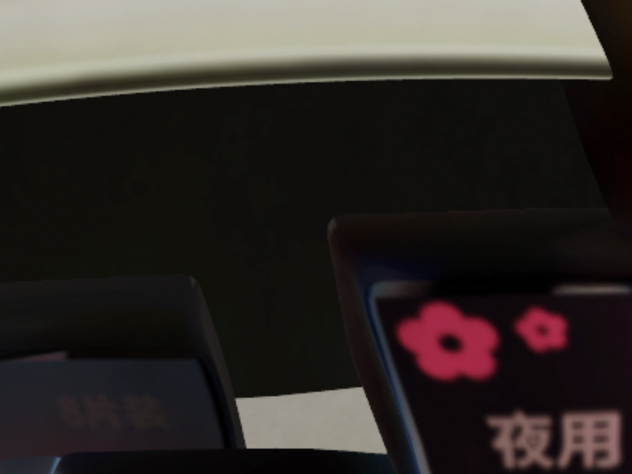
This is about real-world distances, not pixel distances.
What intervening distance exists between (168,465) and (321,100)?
12.92 inches

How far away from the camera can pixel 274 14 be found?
13.1 centimetres

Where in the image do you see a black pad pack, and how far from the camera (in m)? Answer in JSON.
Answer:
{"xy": [596, 401], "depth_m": 0.138}

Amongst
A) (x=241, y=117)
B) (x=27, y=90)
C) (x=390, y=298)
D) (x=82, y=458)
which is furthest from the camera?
(x=241, y=117)

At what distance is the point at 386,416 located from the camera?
0.198m

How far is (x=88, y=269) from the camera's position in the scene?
1.633 feet

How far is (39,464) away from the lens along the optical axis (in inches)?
7.67

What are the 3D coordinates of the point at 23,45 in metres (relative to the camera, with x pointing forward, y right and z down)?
(0.128, -0.057, -0.036)

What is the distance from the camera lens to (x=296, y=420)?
1.590 feet

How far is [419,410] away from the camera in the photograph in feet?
0.519

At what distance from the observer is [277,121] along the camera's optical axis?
0.487m

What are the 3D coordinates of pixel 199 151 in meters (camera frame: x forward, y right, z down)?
(0.487, -0.081, -0.058)

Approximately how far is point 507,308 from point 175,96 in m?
0.377

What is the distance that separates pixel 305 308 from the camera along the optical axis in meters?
0.515

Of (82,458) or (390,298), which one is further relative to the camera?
(82,458)

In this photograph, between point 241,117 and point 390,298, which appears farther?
point 241,117

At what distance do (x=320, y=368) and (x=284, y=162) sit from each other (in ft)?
0.502

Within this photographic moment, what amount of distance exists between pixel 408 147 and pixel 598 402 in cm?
37.2
